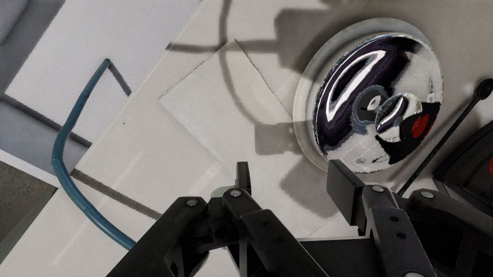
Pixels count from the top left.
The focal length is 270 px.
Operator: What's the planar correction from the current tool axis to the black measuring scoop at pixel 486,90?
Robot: 242 millimetres right, then 34 millimetres up
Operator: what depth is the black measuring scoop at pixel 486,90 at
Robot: Around 295 millimetres
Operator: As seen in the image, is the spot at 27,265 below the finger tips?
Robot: Yes
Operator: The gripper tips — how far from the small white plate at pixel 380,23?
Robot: Around 158 millimetres
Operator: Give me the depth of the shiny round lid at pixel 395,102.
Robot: Around 212 millimetres
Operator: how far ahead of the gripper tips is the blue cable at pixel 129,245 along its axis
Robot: Around 37 millimetres
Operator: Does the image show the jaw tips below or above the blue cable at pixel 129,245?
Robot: Above
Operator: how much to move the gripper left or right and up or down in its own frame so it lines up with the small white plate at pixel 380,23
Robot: 90 millimetres right, then 96 millimetres up
